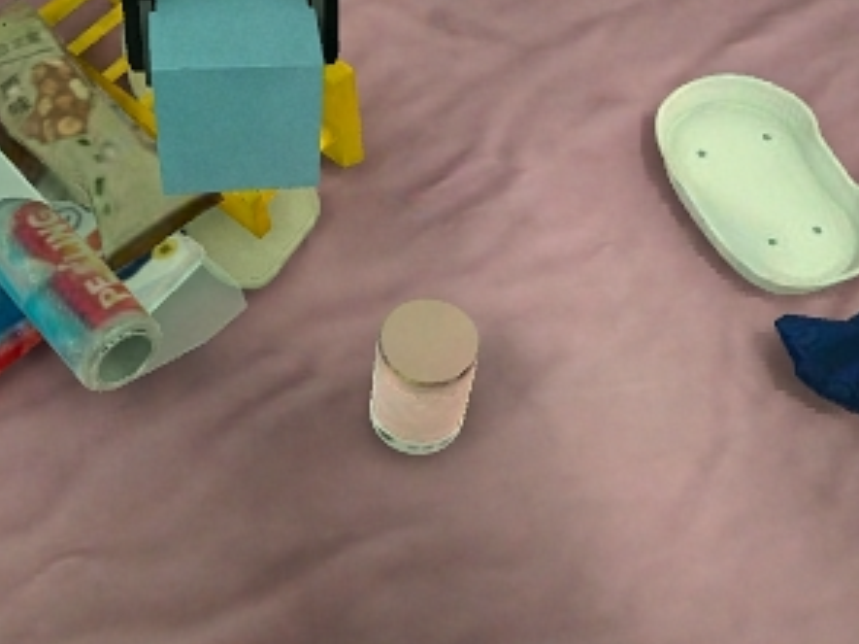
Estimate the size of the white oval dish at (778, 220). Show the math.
True span ~ 16.1 cm
Edge pixels: (693, 81), (836, 282)
Span in the image = sqrt((836 - 693)**2 + (282 - 81)**2) = 247 px
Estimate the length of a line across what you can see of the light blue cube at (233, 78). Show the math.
True span ~ 6.8 cm
Edge pixels: (151, 78), (323, 78)
Span in the image = 323 - 151 = 172 px
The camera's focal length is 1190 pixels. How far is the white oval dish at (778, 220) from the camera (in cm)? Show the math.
Depth = focal length * true span / span in the image = 1190 * 16.1 / 247 = 77.6 cm
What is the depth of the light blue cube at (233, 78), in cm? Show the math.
Depth = focal length * true span / span in the image = 1190 * 6.8 / 172 = 47.0 cm
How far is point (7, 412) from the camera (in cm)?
62.0
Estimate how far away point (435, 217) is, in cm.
71.6
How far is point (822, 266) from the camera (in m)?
0.71
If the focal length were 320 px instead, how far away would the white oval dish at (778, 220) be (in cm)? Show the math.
Depth = focal length * true span / span in the image = 320 * 16.1 / 247 = 20.9 cm
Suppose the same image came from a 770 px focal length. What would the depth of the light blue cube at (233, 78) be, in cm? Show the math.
Depth = focal length * true span / span in the image = 770 * 6.8 / 172 = 30.4 cm
